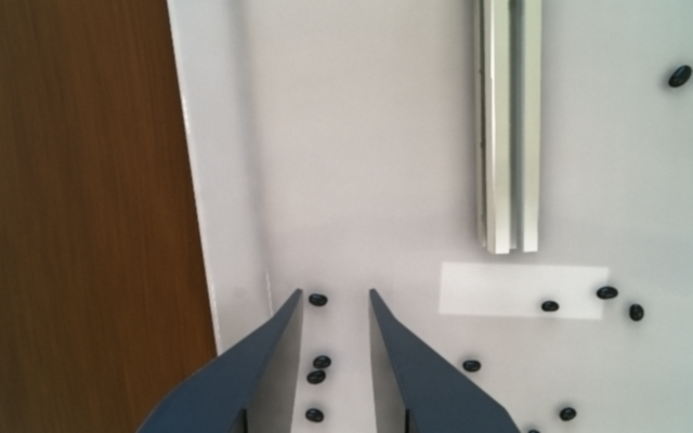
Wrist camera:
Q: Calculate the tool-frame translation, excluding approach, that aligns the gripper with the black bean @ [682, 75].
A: right 15.2 centimeters and up 9.6 centimeters
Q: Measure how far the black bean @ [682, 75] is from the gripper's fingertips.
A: 18.1 centimeters
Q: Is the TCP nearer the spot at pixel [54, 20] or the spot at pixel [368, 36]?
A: the spot at pixel [368, 36]
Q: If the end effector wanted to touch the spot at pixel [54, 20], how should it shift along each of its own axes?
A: left 13.2 centimeters, up 12.3 centimeters and forward 3.7 centimeters
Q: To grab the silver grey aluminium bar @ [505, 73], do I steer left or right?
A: right
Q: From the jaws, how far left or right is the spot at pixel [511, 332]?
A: right 9.0 centimeters
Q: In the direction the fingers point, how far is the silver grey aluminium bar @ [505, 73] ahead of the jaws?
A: 1.0 centimeters
